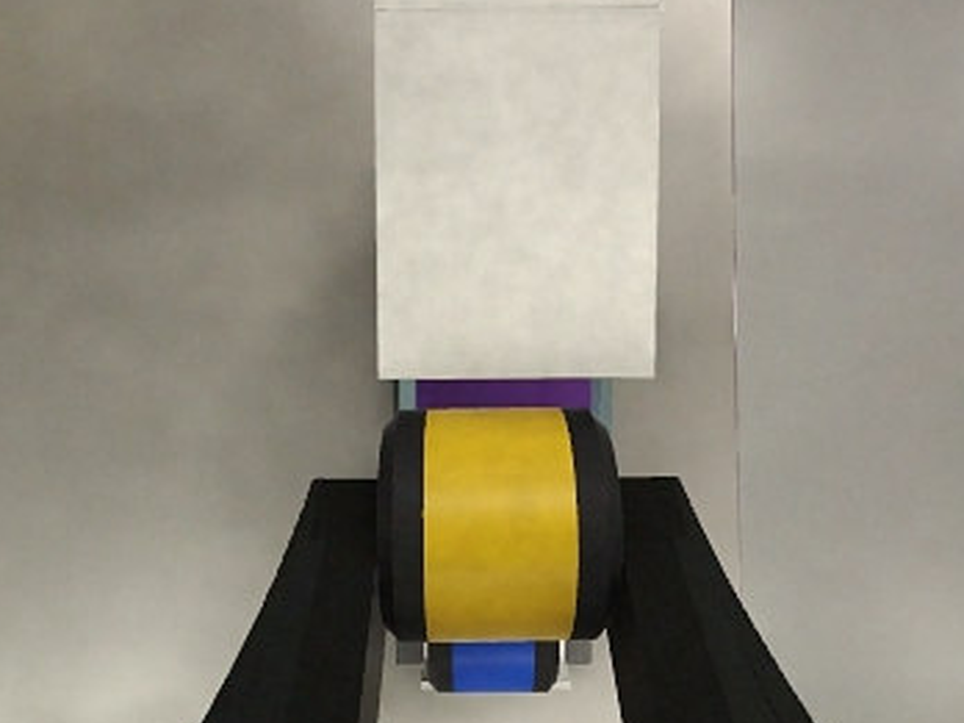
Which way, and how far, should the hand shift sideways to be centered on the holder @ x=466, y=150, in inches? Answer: left 0.2
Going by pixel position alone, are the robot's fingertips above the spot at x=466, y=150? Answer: no
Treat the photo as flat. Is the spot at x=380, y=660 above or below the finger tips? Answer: below
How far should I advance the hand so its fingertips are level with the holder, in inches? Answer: 1.2
